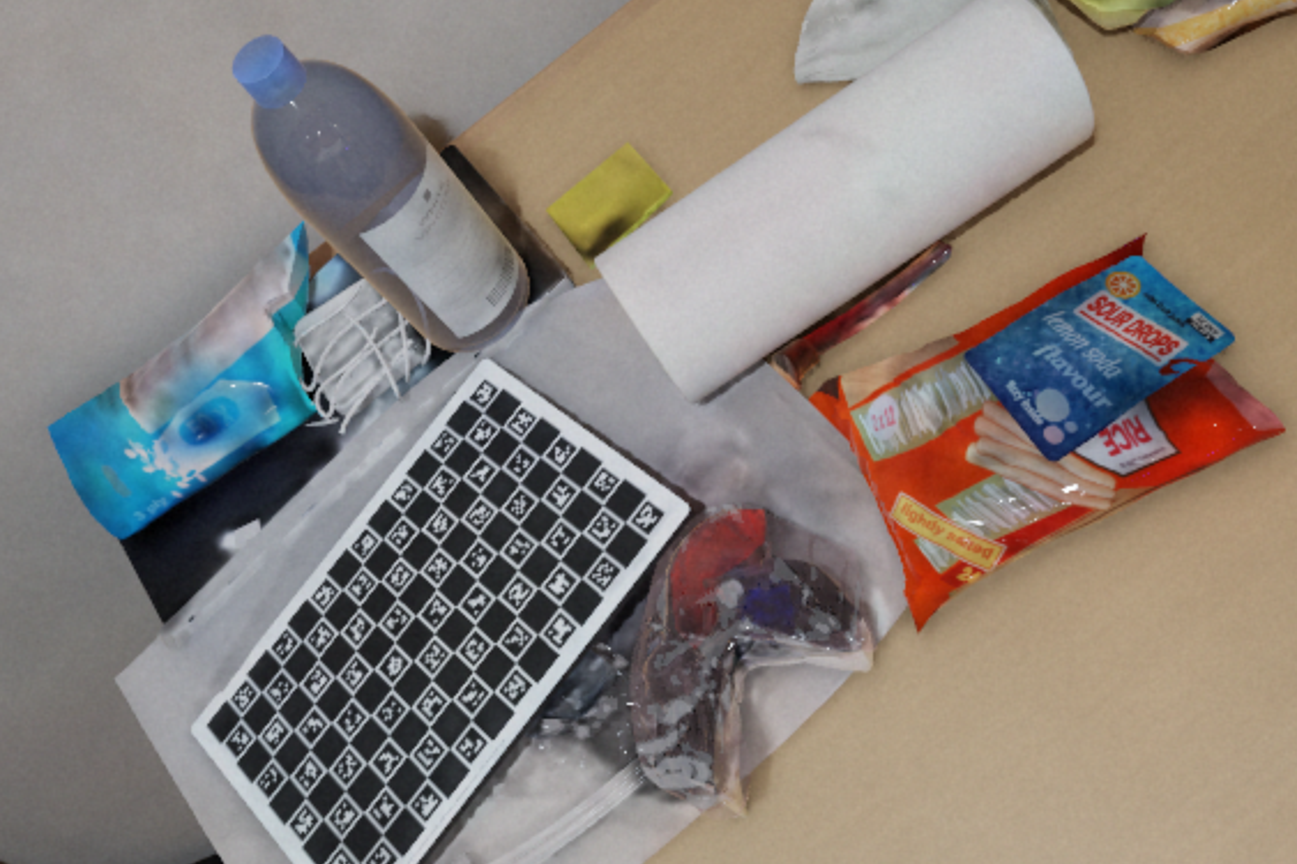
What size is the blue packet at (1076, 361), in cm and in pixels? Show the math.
Real size ~ 11.9 cm
Endpoints: (1006, 410), (1181, 291)
Apparent size = sqrt((1181 - 1006)**2 + (410 - 291)**2) = 212 px
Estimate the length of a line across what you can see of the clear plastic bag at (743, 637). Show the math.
Real size ~ 15.7 cm
Endpoints: (640, 763), (825, 539)
Apparent size = sqrt((825 - 640)**2 + (763 - 539)**2) = 291 px
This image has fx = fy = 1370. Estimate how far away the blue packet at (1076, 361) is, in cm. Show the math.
Distance from the camera = focal length * real size / apparent size = 1370 * 11.9 / 212 = 76.9 cm
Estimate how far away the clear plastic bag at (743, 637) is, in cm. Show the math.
Distance from the camera = focal length * real size / apparent size = 1370 * 15.7 / 291 = 73.9 cm
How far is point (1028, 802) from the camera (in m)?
0.688
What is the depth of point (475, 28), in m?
0.951
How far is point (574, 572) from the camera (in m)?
0.780
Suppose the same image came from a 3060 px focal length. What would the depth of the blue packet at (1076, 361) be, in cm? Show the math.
Distance from the camera = focal length * real size / apparent size = 3060 * 11.9 / 212 = 171.8 cm
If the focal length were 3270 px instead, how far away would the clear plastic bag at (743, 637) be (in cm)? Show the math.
Distance from the camera = focal length * real size / apparent size = 3270 * 15.7 / 291 = 176.4 cm
